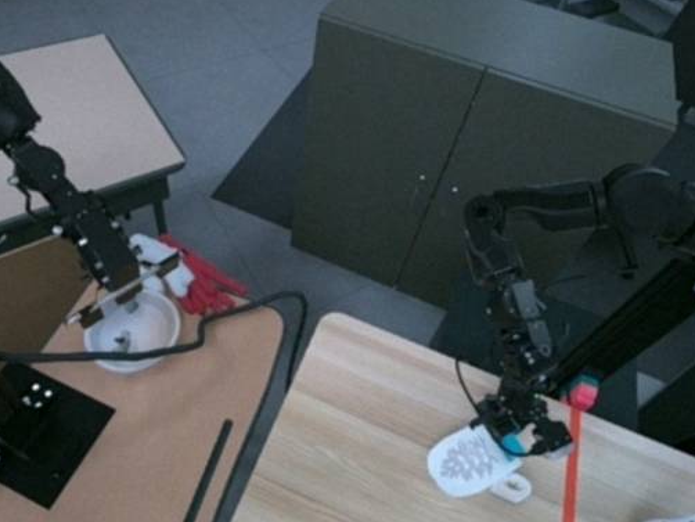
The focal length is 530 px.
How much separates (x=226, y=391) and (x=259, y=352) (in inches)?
4.00

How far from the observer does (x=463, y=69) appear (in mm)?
1314

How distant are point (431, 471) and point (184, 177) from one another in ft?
5.917

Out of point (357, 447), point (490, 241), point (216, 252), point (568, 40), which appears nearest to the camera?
point (490, 241)

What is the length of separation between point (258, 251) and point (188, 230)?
304 mm

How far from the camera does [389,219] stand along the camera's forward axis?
1814 mm

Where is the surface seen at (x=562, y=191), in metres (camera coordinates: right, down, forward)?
(0.321, -0.106, 0.819)

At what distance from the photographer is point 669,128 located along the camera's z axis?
1.264 meters

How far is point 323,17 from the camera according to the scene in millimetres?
1339

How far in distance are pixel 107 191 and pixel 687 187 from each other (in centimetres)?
112.5

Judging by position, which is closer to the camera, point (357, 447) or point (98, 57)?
point (357, 447)

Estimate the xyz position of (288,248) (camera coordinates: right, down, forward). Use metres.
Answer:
(-0.246, -0.055, 2.188)

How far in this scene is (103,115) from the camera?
4.384ft

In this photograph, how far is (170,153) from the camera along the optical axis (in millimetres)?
1297

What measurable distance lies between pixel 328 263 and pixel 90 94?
1.117 metres

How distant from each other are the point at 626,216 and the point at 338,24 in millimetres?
879

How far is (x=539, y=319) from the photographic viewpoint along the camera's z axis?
0.795 meters

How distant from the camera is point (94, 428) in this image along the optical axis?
3.098 ft

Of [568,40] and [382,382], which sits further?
[568,40]

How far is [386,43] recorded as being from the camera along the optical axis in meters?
1.327

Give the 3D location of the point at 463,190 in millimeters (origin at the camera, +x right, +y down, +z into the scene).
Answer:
(342, -215, 1608)

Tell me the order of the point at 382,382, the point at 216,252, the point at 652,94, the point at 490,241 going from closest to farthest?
the point at 490,241 < the point at 382,382 < the point at 652,94 < the point at 216,252
